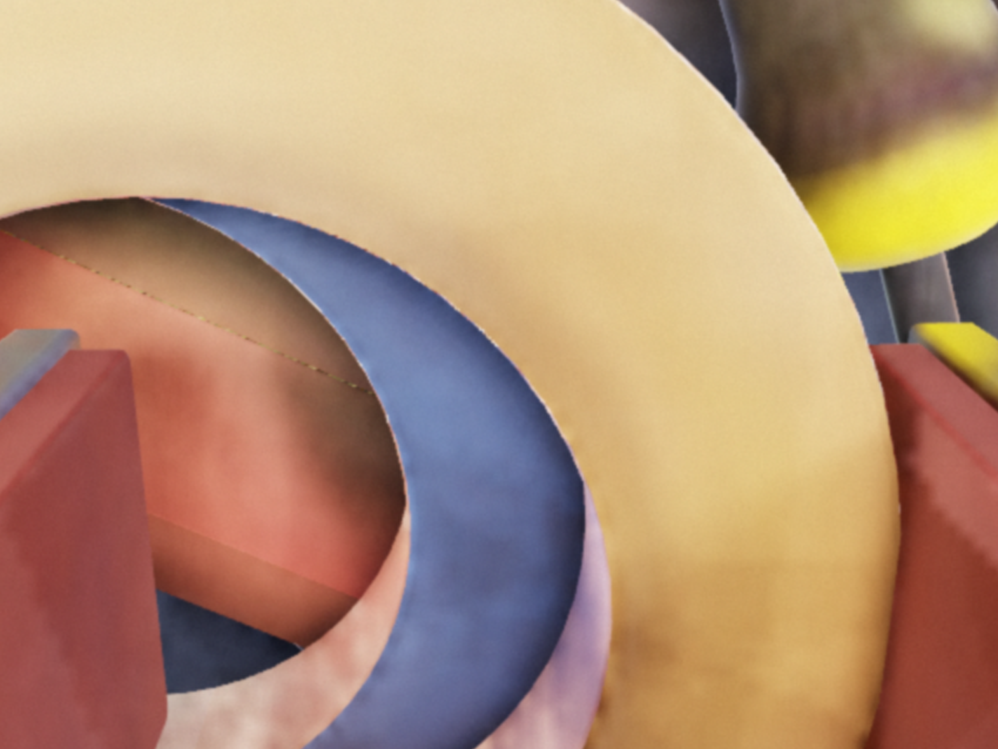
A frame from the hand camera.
TCP vertical move in camera frame for point column 927, row 70	Up
point column 927, row 70 offset left or right of the jaws	Right: 1.0 inches
gripper advance to level with point column 927, row 70	0.4 inches
